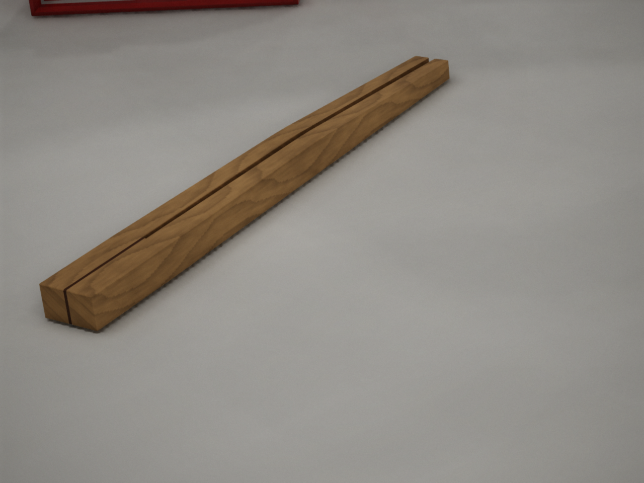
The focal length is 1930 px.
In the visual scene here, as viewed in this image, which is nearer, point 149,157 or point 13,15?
point 149,157

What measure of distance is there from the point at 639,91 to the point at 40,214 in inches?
6.15

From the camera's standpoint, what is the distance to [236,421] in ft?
1.215

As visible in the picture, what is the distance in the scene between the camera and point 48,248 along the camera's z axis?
448mm

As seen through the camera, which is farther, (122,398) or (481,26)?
(481,26)

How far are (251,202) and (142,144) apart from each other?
0.062m

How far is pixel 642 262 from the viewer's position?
16.23 inches

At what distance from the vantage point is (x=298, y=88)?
1.715 ft

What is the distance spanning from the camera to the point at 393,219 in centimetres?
44.4

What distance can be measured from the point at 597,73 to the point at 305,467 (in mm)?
195

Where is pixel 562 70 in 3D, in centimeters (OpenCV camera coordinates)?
(6.4, -4.6, 51.5)

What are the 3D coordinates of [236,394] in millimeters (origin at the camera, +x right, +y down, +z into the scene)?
(-17, 30, 380)

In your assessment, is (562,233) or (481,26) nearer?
(562,233)

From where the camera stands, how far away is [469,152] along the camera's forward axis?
0.473m

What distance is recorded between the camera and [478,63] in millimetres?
526

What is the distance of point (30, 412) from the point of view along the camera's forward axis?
0.381 meters

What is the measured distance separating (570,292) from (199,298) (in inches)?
3.14
